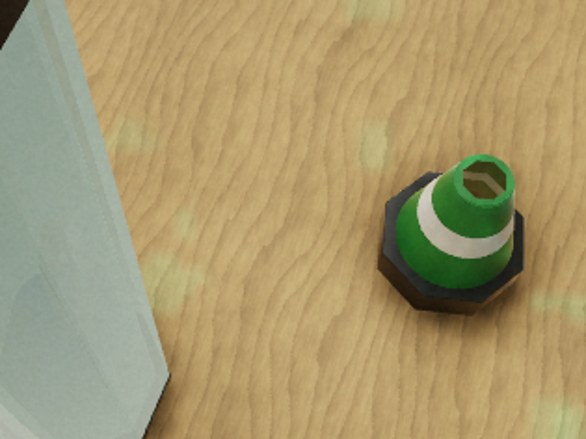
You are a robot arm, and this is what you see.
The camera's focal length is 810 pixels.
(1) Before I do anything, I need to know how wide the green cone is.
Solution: Approx. 3 cm
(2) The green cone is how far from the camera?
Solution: Approx. 17 cm
